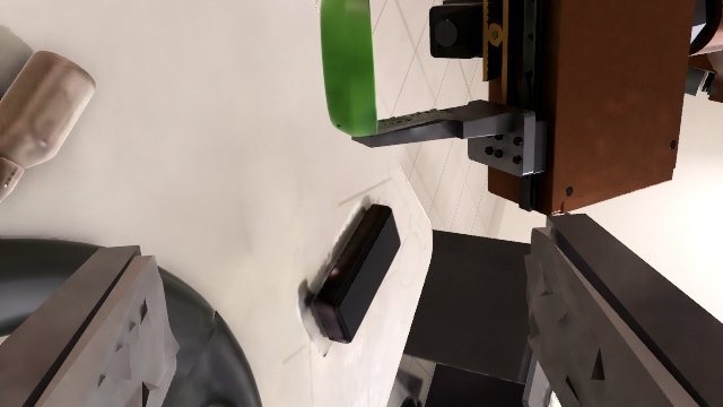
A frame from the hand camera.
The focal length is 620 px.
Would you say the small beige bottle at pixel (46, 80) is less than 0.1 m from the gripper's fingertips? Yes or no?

No.

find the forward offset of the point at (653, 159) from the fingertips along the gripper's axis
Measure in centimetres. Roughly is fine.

Around 22 cm.

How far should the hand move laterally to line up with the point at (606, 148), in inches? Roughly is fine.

5 in to the right.

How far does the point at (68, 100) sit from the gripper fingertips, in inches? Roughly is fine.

Around 11 in.

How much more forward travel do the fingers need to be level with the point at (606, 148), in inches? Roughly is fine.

Around 8 in.

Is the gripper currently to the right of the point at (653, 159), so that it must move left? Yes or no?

No.

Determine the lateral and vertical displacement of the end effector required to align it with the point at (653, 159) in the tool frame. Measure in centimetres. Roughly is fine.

15 cm to the right; 5 cm down.

